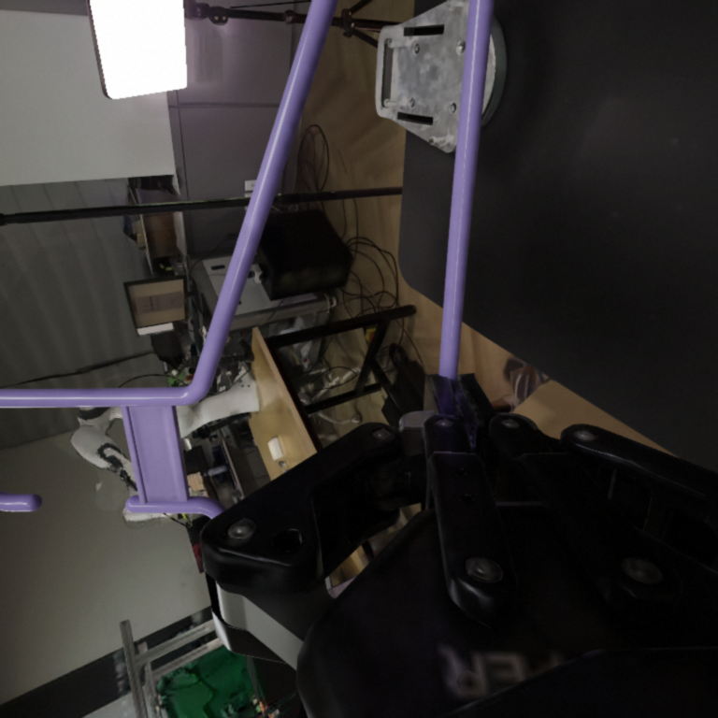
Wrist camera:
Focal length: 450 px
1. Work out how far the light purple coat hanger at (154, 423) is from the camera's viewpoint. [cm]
approximately 17.1 centimeters
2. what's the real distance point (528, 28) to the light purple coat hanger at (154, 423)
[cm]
approximately 62.1 centimeters
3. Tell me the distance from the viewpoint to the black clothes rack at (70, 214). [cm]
approximately 98.6 centimeters
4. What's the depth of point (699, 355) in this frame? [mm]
approximately 463 millimeters
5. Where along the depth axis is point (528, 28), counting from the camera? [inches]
approximately 21.1 inches
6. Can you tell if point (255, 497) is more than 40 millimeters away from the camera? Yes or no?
yes
